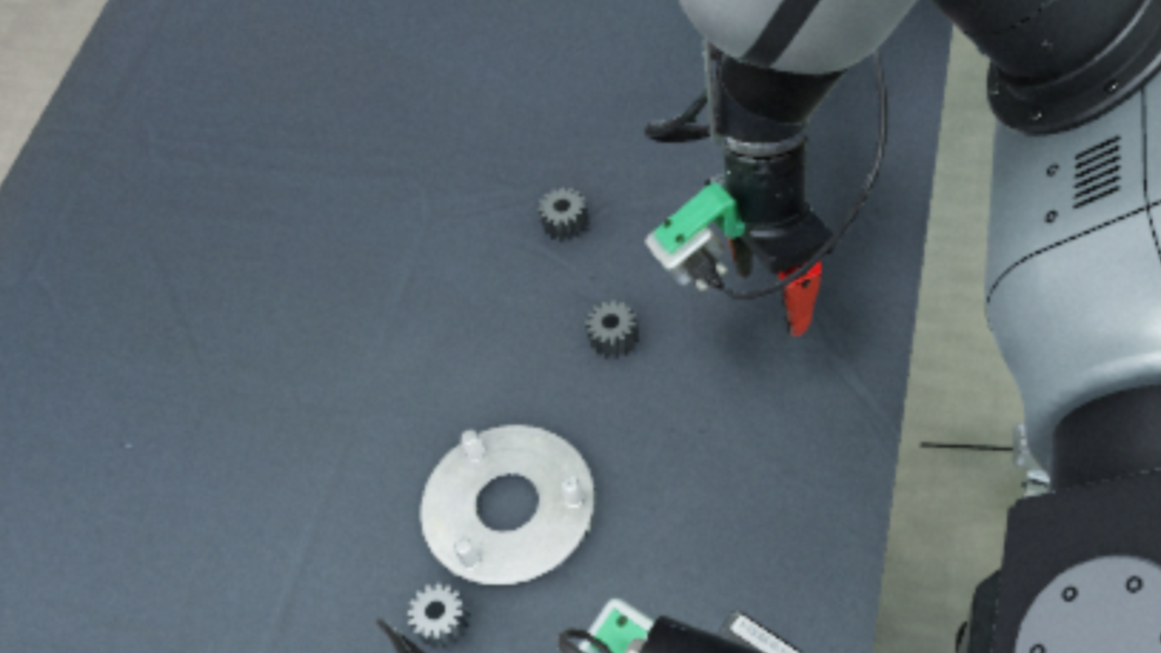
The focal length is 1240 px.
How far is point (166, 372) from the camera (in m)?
1.08
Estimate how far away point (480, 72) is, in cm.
122.4
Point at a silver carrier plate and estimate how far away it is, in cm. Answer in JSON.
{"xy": [569, 471], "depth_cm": 97.8}
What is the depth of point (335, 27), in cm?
128.3
